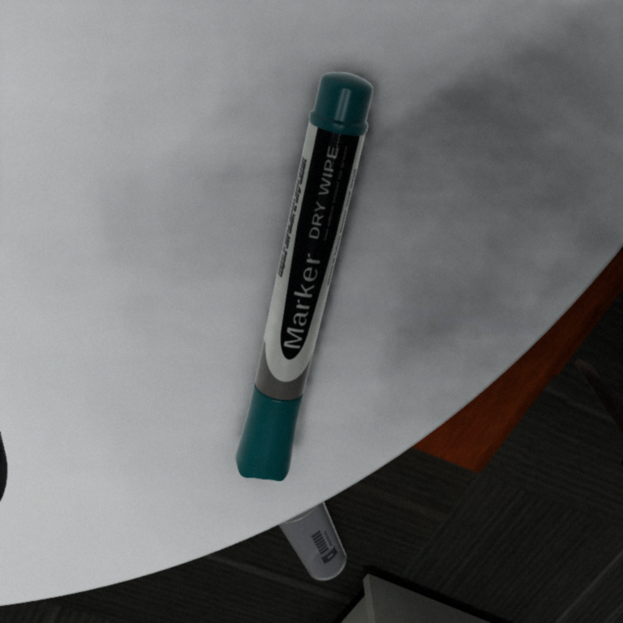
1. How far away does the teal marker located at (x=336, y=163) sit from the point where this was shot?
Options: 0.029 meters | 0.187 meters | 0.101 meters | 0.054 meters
0.187 meters
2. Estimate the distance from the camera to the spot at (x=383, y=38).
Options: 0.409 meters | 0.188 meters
0.188 meters
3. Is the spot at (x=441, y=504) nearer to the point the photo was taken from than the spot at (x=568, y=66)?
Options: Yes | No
No
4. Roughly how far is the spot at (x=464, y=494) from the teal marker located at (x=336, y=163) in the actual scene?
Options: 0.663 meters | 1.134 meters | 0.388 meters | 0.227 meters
1.134 meters
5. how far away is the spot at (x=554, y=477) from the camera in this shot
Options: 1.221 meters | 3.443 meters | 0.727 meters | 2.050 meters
1.221 meters
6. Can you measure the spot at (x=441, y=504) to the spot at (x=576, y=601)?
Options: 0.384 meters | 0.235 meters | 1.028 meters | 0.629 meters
0.384 meters
